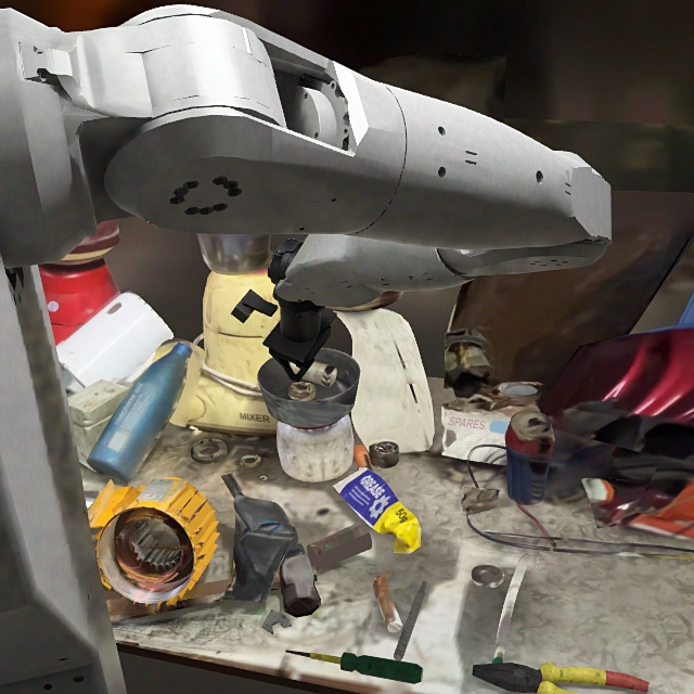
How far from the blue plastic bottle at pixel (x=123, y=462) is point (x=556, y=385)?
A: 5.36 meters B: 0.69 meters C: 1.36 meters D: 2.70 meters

B

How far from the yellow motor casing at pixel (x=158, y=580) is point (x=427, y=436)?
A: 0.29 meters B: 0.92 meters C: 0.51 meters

C

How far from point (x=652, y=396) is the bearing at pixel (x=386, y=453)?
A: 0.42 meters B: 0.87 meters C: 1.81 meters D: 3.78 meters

A

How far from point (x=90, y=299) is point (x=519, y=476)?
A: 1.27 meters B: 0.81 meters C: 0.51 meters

B

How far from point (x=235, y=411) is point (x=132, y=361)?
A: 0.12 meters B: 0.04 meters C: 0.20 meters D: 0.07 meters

C

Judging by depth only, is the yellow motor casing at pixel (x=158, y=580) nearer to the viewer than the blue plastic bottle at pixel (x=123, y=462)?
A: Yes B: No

A

